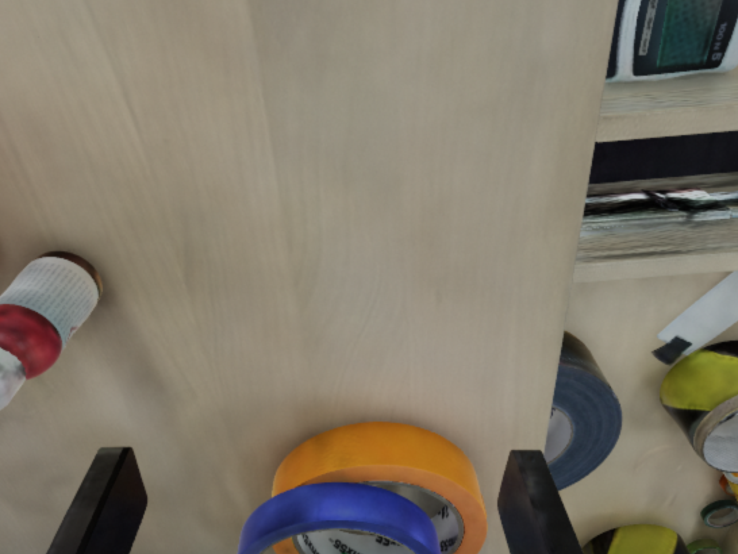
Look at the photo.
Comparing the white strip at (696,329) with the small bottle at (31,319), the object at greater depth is the white strip.
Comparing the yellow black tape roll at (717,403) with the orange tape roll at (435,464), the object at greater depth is the yellow black tape roll.
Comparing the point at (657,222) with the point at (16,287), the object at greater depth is the point at (657,222).
